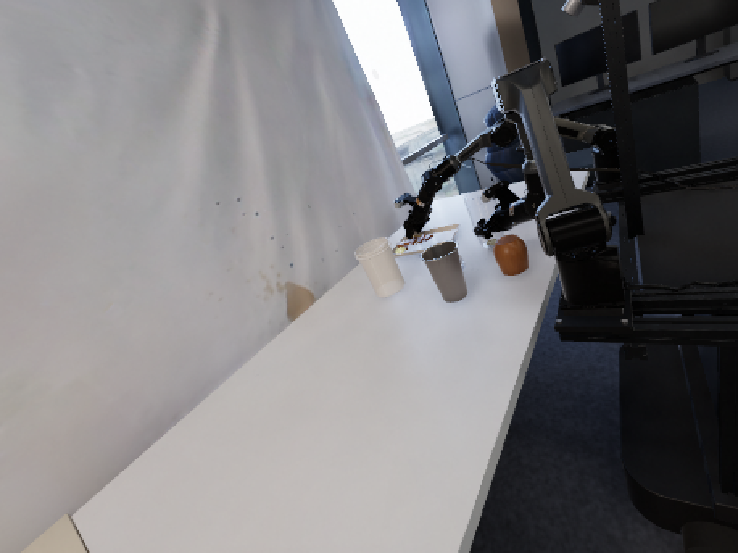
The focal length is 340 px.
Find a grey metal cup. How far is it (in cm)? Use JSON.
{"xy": [440, 253], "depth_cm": 79.9}
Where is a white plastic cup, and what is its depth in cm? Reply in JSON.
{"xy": [373, 255], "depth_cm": 87.1}
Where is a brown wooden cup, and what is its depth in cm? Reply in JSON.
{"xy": [516, 261], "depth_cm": 76.4}
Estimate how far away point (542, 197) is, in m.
0.713
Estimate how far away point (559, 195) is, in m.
0.519
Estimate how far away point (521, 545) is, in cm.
93.7
